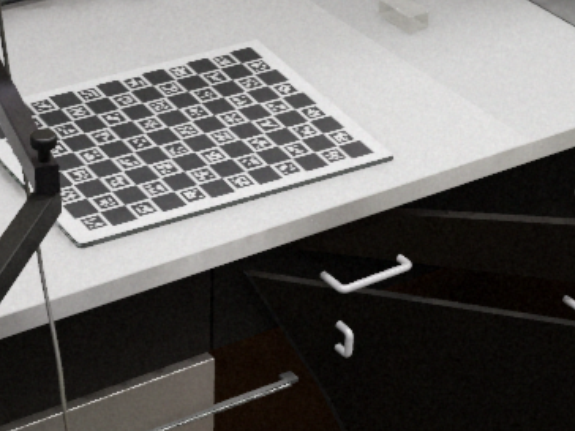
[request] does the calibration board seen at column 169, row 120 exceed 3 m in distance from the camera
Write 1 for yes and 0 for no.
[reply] 0
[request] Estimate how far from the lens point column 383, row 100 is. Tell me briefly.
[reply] I'd say 2.64 m.
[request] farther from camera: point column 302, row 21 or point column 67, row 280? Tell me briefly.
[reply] Farther: point column 302, row 21
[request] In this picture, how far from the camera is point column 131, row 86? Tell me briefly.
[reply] 2.60 m or so.
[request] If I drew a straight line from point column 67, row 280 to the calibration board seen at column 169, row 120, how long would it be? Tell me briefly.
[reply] It comes to 0.33 m.
